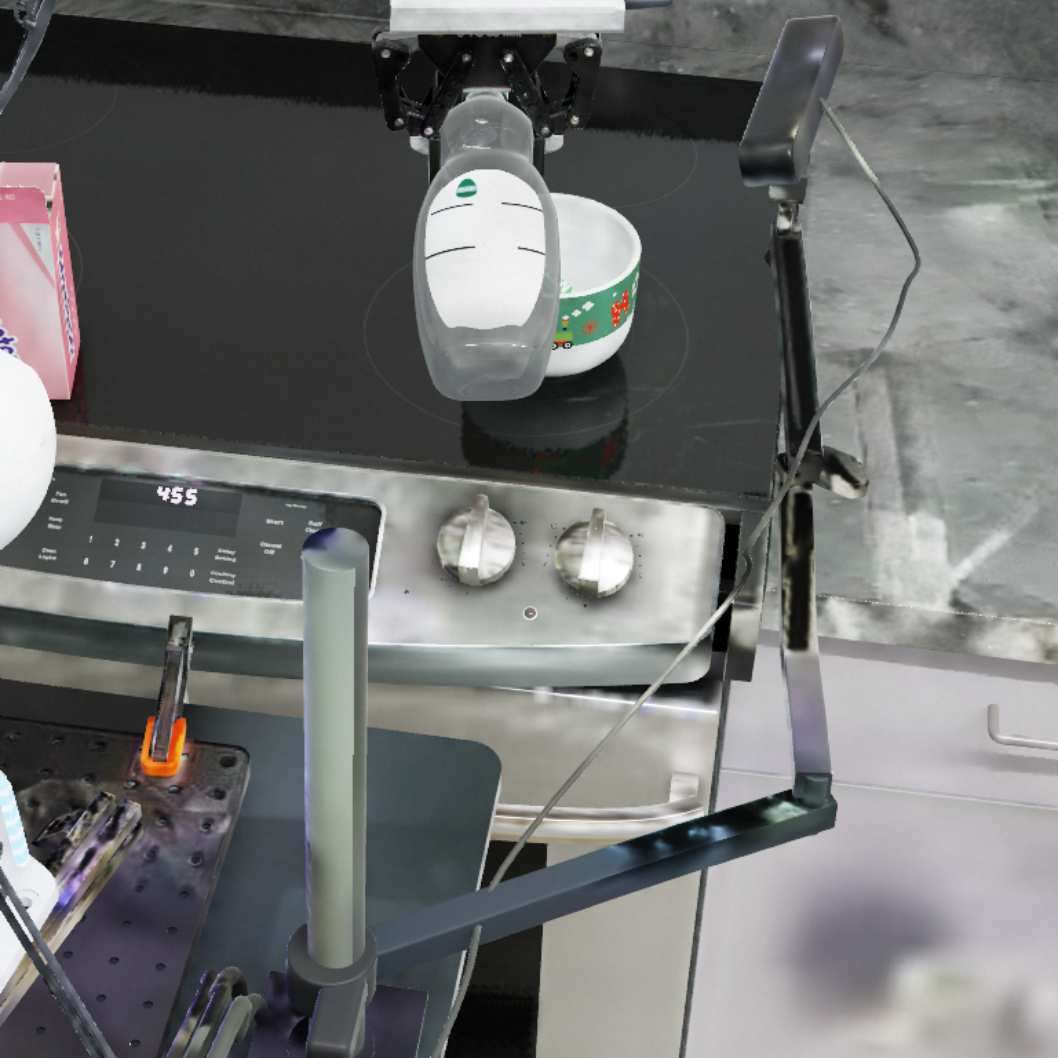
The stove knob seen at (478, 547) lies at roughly 1.62 m from the camera.
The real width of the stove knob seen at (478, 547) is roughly 0.05 m.
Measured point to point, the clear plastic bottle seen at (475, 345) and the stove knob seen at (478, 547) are 0.18 m apart.
